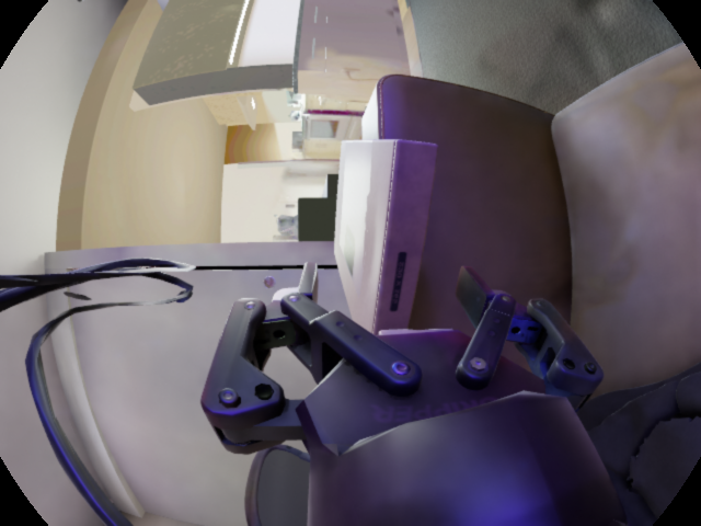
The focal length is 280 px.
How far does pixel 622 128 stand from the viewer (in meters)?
0.167

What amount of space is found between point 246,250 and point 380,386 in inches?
55.86

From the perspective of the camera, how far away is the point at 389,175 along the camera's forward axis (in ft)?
0.475

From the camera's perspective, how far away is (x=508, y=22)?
27.14 inches

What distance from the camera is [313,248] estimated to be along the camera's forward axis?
1434mm

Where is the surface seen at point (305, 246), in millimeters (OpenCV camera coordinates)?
(-238, -89, 1427)

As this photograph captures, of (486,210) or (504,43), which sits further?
(504,43)

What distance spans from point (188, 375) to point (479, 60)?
2.291 meters

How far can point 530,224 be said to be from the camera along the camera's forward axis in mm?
283

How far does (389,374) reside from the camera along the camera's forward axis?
0.236 ft

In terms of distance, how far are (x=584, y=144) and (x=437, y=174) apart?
0.202 metres

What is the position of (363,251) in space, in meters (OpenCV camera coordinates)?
(0.010, -0.009, 0.218)

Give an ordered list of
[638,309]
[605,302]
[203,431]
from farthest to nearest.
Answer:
[203,431] > [605,302] > [638,309]

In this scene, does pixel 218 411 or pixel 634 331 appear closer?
pixel 218 411

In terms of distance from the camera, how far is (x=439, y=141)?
0.876ft

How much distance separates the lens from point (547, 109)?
664 mm

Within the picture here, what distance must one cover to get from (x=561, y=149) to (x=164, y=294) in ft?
5.699
